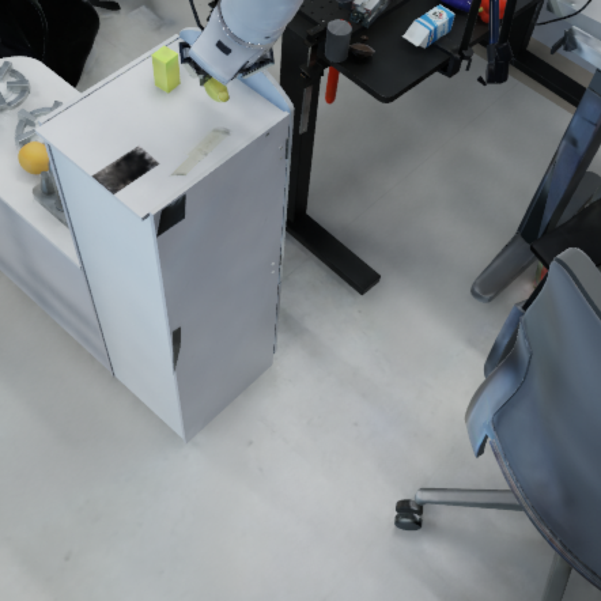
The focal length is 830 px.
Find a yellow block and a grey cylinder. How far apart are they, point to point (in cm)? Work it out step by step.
Yellow block: pixel (169, 64), depth ≈ 126.0 cm
Grey cylinder: pixel (333, 41), depth ≈ 148.4 cm
Offset across the image ≈ 28.2 cm
Depth offset = 148.4 - 126.0 = 22.4 cm
Distance = sqrt(offset across the image^2 + depth offset^2) = sqrt(28.2^2 + 22.4^2) = 36.0 cm
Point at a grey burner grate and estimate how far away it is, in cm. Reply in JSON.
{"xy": [12, 93], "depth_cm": 179.0}
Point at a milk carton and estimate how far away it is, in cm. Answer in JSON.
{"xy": [442, 23], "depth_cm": 154.5}
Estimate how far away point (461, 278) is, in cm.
217.5
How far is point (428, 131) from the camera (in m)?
2.444
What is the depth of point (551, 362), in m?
1.156
